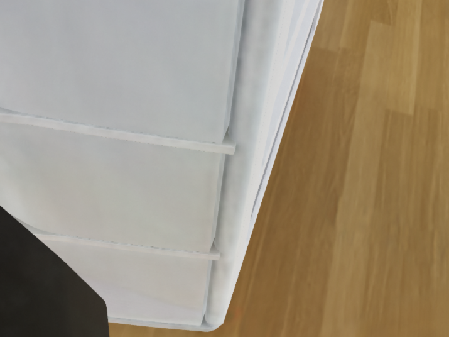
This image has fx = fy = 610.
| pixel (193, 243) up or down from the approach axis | Down. |
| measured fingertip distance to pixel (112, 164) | 6.1 in. |
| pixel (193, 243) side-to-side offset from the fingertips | Left 2.1 in. |
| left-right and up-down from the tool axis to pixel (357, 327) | Right 1.2 in; down 6.2 in. |
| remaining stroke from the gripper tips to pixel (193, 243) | 6.7 in. |
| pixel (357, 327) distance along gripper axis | 11.9 in. |
